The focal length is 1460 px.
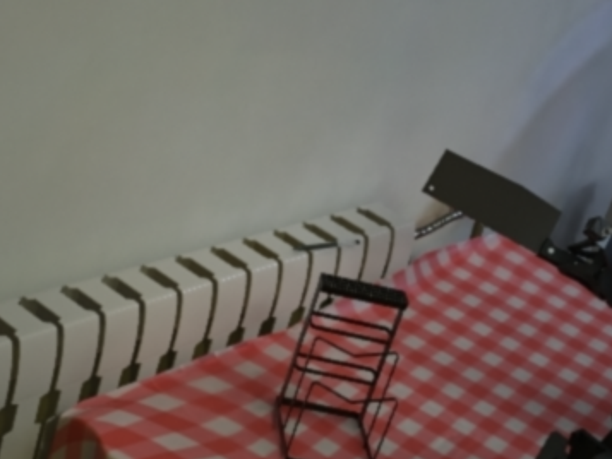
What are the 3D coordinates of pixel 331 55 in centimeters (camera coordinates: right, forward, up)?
(3.6, 205.5, 24.4)

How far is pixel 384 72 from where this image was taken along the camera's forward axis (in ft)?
7.187

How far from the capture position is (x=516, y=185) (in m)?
2.124

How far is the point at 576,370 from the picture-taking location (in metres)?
2.285

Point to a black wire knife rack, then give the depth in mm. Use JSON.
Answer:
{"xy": [364, 295], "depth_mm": 1842}

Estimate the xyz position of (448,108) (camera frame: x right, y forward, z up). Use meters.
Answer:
(0.233, 2.403, 0.198)

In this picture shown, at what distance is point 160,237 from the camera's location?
1946mm

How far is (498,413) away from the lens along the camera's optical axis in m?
2.094

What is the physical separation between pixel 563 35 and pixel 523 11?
18.8 cm

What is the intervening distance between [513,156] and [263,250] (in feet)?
2.456

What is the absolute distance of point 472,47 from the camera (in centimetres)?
236.3

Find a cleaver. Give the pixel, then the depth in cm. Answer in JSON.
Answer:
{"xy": [506, 214], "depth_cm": 210.5}

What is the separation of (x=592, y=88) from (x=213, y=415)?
4.142 feet

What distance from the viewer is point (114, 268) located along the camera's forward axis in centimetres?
189.9

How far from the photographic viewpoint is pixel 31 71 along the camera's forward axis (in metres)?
1.602

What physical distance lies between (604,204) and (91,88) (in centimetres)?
173.7
